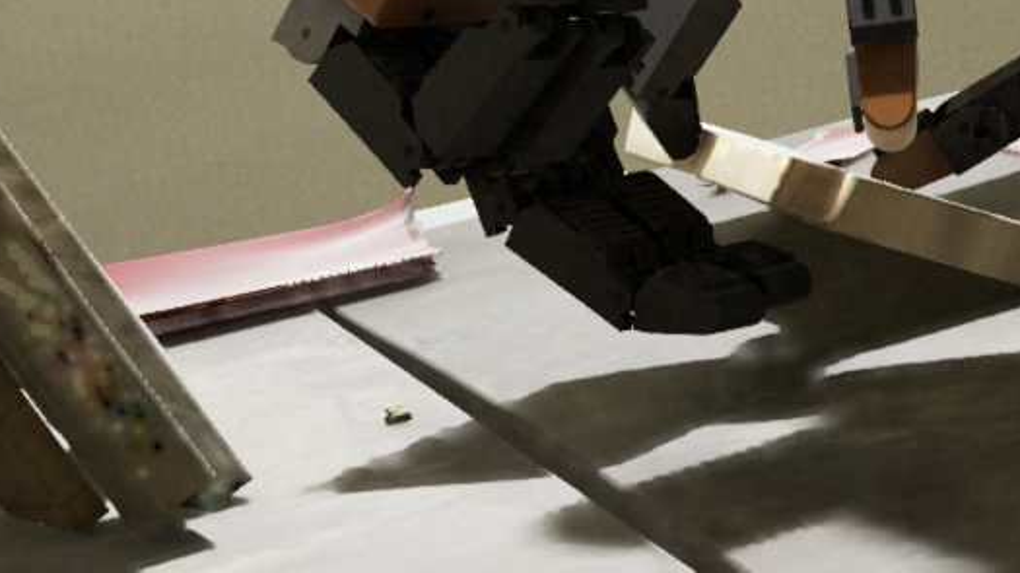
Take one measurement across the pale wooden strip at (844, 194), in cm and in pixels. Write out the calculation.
Physical size ≈ 1.9 cm
Edge pixels: (833, 230), (852, 171)
Apparent size = √((852 - 833)² + (230 - 171)²) = 62 px
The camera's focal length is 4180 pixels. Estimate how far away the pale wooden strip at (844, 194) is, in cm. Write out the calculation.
Depth = focal length · physical size / apparent size = 4180 · 1.9 / 62 = 128.1 cm
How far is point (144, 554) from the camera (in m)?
1.19
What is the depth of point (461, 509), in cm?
113.7
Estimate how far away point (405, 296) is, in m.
1.69
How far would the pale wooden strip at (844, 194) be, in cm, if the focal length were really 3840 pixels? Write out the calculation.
Depth = focal length · physical size / apparent size = 3840 · 1.9 / 62 = 117.7 cm
